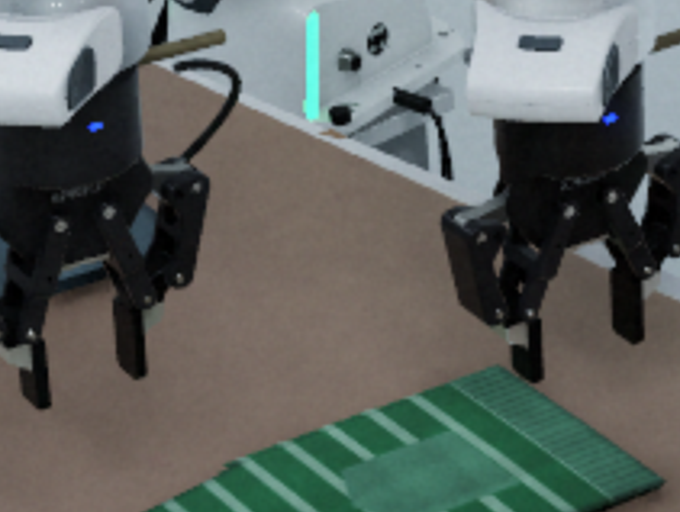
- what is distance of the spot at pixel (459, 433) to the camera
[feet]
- Approx. 5.8 feet.
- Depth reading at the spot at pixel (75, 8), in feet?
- Approx. 5.1 feet.
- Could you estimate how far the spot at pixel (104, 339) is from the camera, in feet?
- Approx. 6.3 feet.
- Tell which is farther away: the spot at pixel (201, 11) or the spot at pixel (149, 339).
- The spot at pixel (201, 11).
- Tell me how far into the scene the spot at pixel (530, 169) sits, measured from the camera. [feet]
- Approx. 5.5 feet.
